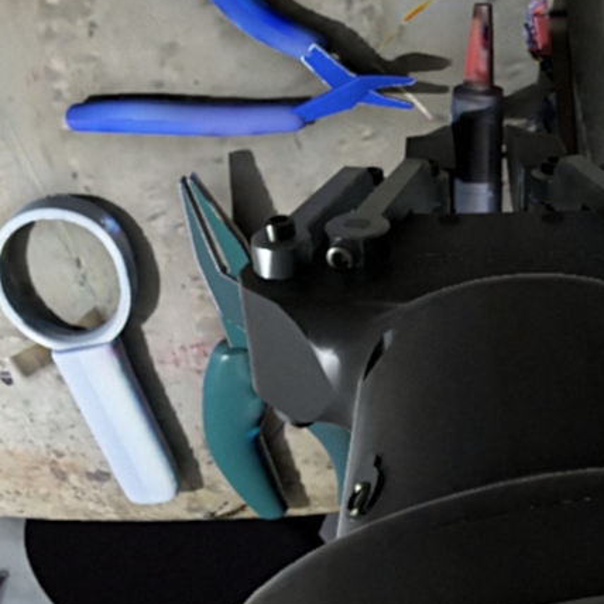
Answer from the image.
Report the depth value at the white magnifier at (44, 282). I need it in centimeters. Roughly is fine. Don't use digits.
=> twenty-nine centimetres
Report the depth value at the green handled needle nose pliers at (227, 428). I need it in centimeters. Roughly is fine. Don't use digits.
=> thirty centimetres
Report the depth value at pixel (6, 61). I need it in centimeters. Roughly is fine. Don't use digits.
=> twenty-six centimetres
Report the depth value at the blue handled pliers at (258, 117). I need it in centimeters. Roughly is fine. Don't use digits.
=> twenty-four centimetres
Report the depth value at pixel (198, 384). I need it in centimeters. Roughly is fine. Don't use digits.
=> thirty-one centimetres
Report the depth value at pixel (281, 363). I need it in centimeters. Roughly is fine. Don't use digits.
=> thirteen centimetres
